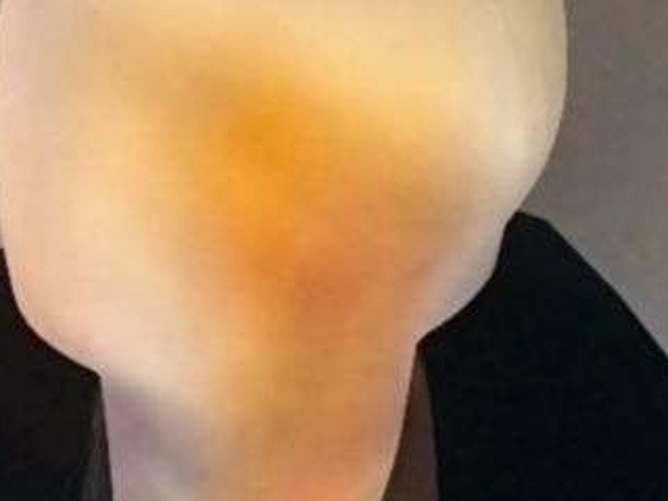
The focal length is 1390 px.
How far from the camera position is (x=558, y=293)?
90 mm

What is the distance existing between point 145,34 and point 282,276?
15 millimetres

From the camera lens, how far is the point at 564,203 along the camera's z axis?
0.20m

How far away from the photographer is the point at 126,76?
2.74 inches

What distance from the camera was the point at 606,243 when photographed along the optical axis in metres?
0.21

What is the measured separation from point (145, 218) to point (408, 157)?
0.049 feet

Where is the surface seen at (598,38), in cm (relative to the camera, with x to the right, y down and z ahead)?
(3.3, -2.7, 18.0)

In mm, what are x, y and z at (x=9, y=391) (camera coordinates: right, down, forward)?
(-20, 9, 83)

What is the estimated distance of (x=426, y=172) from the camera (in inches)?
2.78

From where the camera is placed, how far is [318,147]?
69 millimetres

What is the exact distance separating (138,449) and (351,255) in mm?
24

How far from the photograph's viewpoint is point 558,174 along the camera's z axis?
199 millimetres

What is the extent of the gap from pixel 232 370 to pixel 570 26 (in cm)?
11.0

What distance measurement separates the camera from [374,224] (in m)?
0.07
